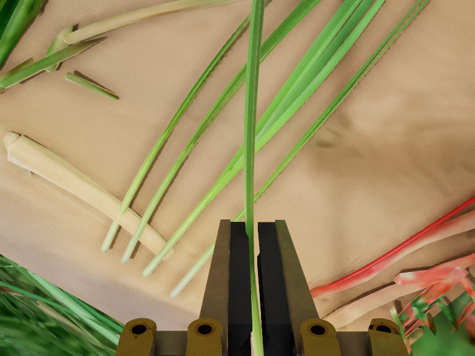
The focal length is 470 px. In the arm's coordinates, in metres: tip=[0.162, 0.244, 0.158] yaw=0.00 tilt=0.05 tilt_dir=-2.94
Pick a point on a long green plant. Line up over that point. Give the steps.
Long green plant: at (303, 88)
Spot straight below the gripper: (255, 156)
Gap right in the image ≈ 0.028 m
Gap up in the image ≈ 0.046 m
Image right, in the arm's axes = (cos(yaw), sin(yaw)) = (cos(0.00), sin(0.00)) = (1.000, 0.000)
Image up, in the arm's axes = (-sin(yaw), cos(yaw)) = (0.000, 1.000)
Move = gap right × image right + gap up × image up = 0.028 × (1.000, 0.000) + 0.046 × (0.000, 1.000) = (0.028, 0.046) m
Goal = tip + move = (0.162, 0.244) + (0.028, 0.046) = (0.190, 0.290) m
Length of the move = √(0.028² + 0.046²) = 0.054 m
Lined up before moving (within 0.02 m)? 0.054 ≥ 0.02, so no
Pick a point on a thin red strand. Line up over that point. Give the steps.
Thin red strand: at (356, 273)
Spot straight below the gripper: (255, 156)
Gap right in the image ≈ 0.074 m
Gap up in the image ≈ -0.086 m
Image right, in the arm's axes = (cos(yaw), sin(yaw)) = (cos(0.00), sin(0.00)) = (1.000, 0.000)
Image up, in the arm's axes = (-sin(yaw), cos(yaw)) = (0.000, 1.000)
Move = gap right × image right + gap up × image up = 0.074 × (1.000, 0.000) + (-0.086) × (0.000, 1.000) = (0.074, -0.086) m
Goal = tip + move = (0.162, 0.244) + (0.074, -0.086) = (0.236, 0.158) m
Length of the move = √(0.074² + (-0.086)²) = 0.113 m
Lined up before moving (within 0.02 m)? 0.113 ≥ 0.02, so no
